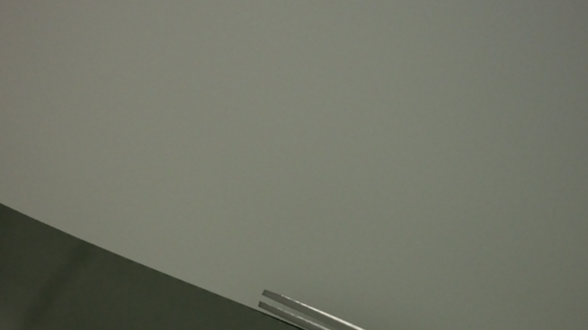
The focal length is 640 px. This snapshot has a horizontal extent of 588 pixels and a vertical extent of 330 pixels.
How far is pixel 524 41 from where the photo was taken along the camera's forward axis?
29.8 centimetres

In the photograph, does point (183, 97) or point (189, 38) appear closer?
point (189, 38)

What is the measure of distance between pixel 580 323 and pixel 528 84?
175mm

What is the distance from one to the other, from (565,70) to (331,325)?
279 mm

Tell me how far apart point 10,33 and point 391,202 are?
26.4cm

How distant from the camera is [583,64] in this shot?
294mm

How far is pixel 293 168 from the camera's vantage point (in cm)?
40.4

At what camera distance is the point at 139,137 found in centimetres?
43.4

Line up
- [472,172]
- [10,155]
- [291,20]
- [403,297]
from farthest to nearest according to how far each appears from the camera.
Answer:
1. [10,155]
2. [403,297]
3. [472,172]
4. [291,20]

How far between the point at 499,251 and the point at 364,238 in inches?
3.38

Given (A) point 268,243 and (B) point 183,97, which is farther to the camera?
(A) point 268,243

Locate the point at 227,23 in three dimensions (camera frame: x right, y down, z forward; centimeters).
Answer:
(-3.6, -7.7, 35.0)

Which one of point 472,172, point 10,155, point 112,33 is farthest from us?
point 10,155

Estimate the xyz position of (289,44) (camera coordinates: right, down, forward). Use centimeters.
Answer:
(-0.2, -6.4, 34.5)

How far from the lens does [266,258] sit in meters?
0.47

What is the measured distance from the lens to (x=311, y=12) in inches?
12.89

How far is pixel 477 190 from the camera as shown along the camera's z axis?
1.192 feet

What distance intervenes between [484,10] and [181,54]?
0.565 ft

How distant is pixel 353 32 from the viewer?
32.6cm

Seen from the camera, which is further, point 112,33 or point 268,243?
point 268,243

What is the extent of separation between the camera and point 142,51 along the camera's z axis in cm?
38.4

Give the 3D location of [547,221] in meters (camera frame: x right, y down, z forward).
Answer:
(0.142, 0.032, 0.359)

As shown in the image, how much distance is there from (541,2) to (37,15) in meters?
0.29
